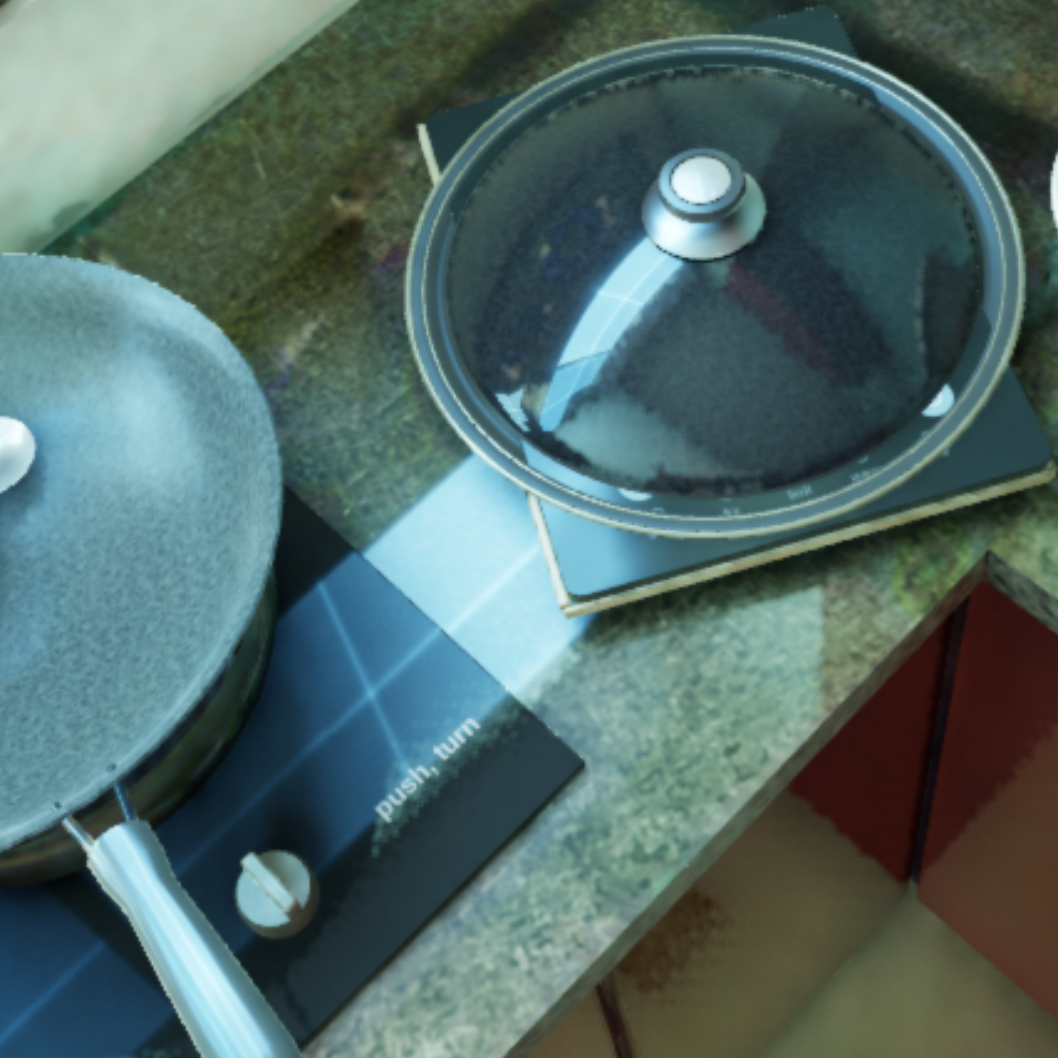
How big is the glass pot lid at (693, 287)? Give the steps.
True span ~ 36.2 cm
Endpoints: (404, 287), (1025, 287)
Span in pixels = 1025 - 404 = 621 px
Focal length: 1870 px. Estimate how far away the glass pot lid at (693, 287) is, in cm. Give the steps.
Distance from the camera = focal length * true span / span in pixels = 1870 * 36.2 / 621 = 109.0 cm
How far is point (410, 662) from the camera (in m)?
1.029
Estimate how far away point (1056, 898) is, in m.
1.383
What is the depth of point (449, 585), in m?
1.061
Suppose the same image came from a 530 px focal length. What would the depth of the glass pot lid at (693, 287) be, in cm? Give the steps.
Distance from the camera = focal length * true span / span in pixels = 530 * 36.2 / 621 = 30.9 cm
